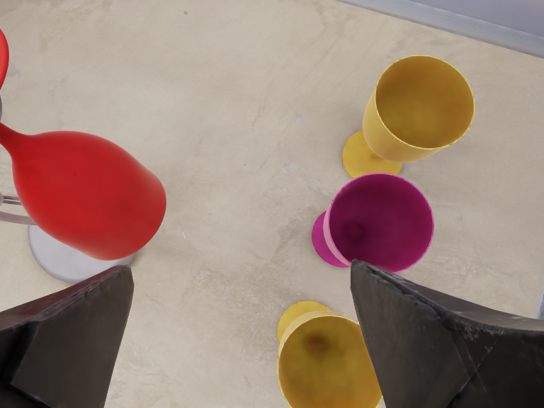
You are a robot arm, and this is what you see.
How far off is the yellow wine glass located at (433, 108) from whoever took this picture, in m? Approx. 0.38 m.
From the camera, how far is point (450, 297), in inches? Approx. 4 in.
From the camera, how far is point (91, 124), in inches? Approx. 20 in.
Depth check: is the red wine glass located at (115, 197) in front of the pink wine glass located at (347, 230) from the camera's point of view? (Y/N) Y.
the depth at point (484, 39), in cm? Approx. 53 cm.
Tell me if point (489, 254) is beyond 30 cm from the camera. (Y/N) Y.
